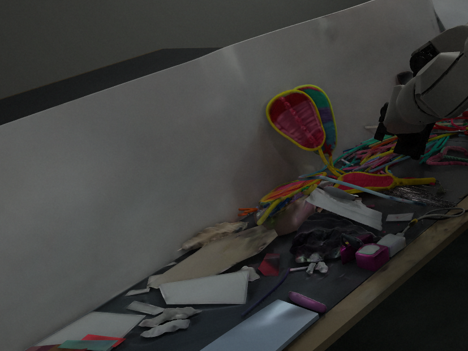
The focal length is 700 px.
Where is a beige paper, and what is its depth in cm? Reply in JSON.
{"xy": [230, 252], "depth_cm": 157.1}
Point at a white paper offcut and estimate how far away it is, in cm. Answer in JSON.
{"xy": [170, 291], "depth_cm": 145.1}
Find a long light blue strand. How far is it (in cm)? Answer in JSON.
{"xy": [326, 178], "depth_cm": 163.2}
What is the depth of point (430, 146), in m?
2.061
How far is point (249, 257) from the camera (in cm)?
156.7
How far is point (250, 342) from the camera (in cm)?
122.5
